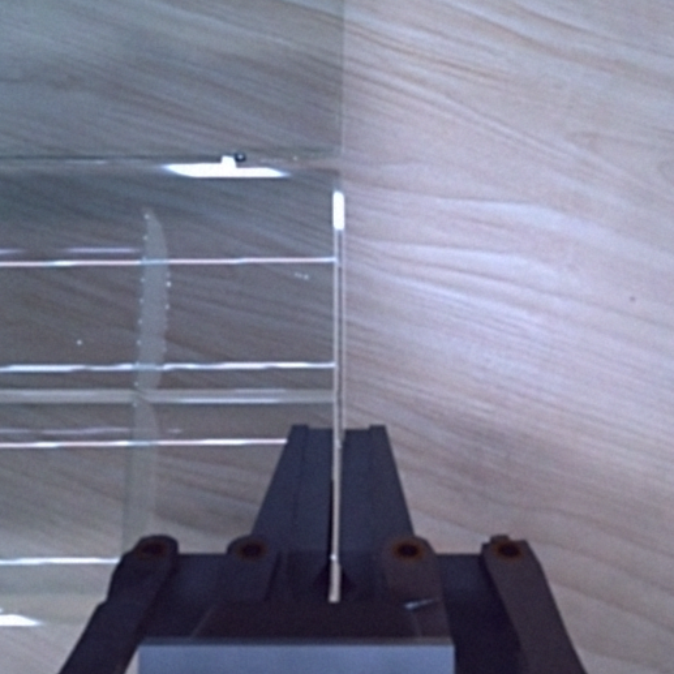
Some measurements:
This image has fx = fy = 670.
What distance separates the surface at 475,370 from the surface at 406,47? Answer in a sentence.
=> From the surface at 475,370 to the surface at 406,47 it is 5.9 inches.
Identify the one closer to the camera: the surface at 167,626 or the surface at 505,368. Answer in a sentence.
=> Looking at the surface at 167,626 and the surface at 505,368, what sits nearer the lens is the surface at 167,626.
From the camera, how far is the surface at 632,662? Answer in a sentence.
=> The scene depth at the surface at 632,662 is 9.4 inches.
